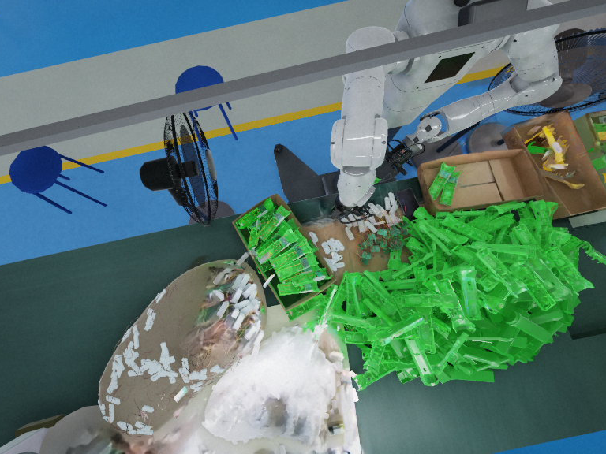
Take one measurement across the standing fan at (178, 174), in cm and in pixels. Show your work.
Real size: about 27.8 cm
Opposite edges: (145, 187), (213, 161)
Size in the image = sqrt((213 - 145)^2 + (187 - 161)^2) = 73 px
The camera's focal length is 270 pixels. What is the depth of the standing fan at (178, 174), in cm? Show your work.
Depth = focal length * real size / size in the image = 270 * 27.8 / 73 = 102.8 cm
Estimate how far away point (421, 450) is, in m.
0.98
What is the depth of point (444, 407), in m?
1.00
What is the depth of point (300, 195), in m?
1.90
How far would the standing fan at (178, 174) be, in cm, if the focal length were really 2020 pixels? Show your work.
Depth = focal length * real size / size in the image = 2020 * 27.8 / 73 = 769.3 cm
